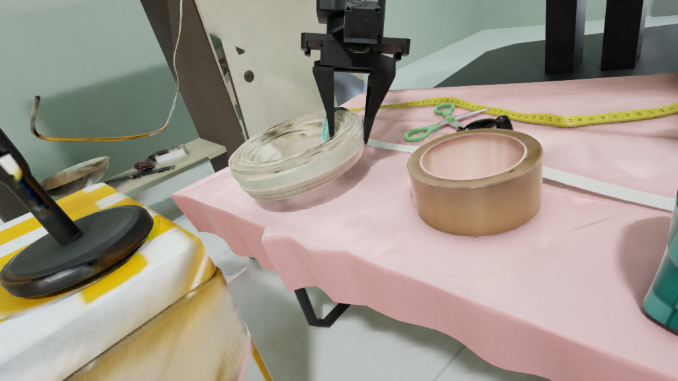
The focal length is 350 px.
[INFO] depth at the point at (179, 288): 11 inches
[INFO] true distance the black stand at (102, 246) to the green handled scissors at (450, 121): 16 inches
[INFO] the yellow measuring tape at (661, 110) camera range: 14 inches
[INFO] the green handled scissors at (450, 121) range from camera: 18 inches
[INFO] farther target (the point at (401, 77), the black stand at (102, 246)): the point at (401, 77)
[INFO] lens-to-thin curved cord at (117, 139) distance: 13 inches
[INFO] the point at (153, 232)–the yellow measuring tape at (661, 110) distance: 20 inches
